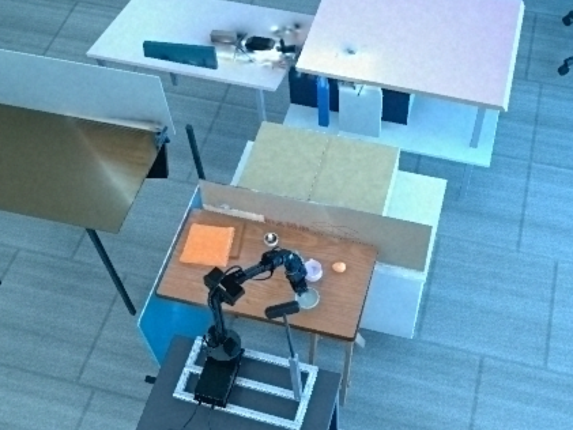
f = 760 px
Q: Quick check: how far is the orange cloth @ 199,246 from the upright thin panel @ 253,204?
A: Close to 0.22 meters.
Q: Relative to the surface at 214,279, how far back does the surface at 342,271 sit?
A: Close to 0.40 meters.
Q: Which one is less deep in the scene, the surface at 304,414 or the surface at 72,315?
A: The surface at 304,414.
Q: What's the z-distance of the upright thin panel @ 253,204 from the camera?
A: Roughly 2.45 meters from the viewpoint.
Q: From the camera's point of view, is the orange cloth @ 199,246 more than 1.8 meters away? (yes/no)
A: Yes
Q: Find the real distance, not the image one, between the surface at 260,116 and the surface at 310,268.
A: ~0.97 meters
Q: What is the depth value of the surface at 181,362?
A: It's 2.31 meters away.
Q: Please report the distance between the lens and the surface at 260,116.
A: 3.16 meters, roughly.
